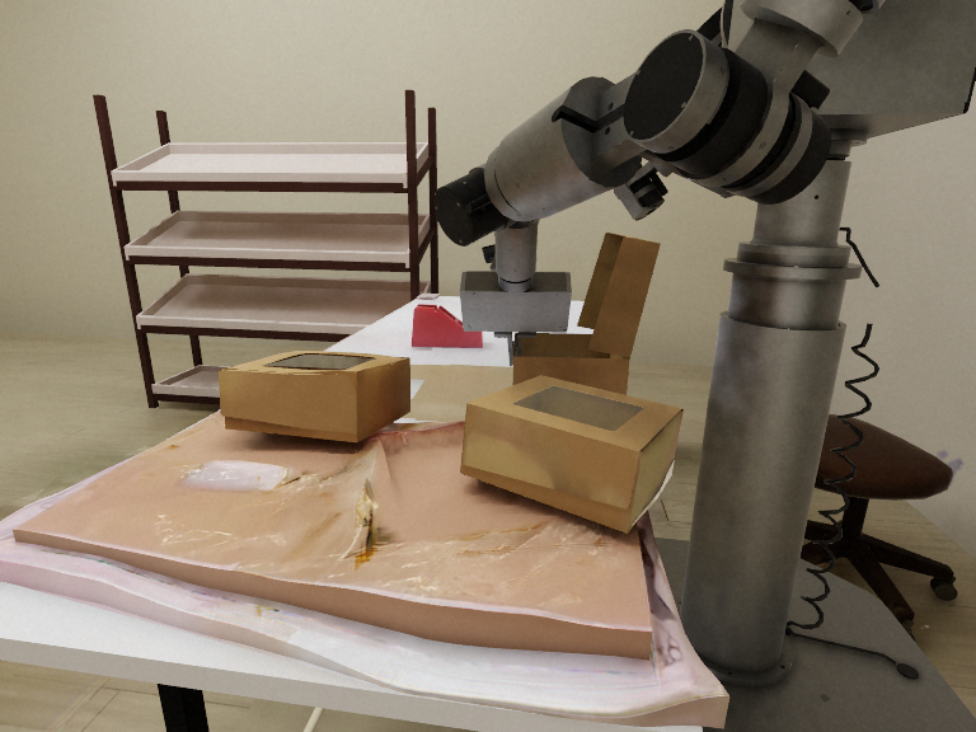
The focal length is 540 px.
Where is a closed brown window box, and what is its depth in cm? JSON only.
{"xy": [309, 378], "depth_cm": 54.8}
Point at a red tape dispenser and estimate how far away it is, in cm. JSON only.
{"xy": [446, 329], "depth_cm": 117.0}
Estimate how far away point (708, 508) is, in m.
0.813
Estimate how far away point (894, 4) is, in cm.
51.6
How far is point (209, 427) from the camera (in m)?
0.638
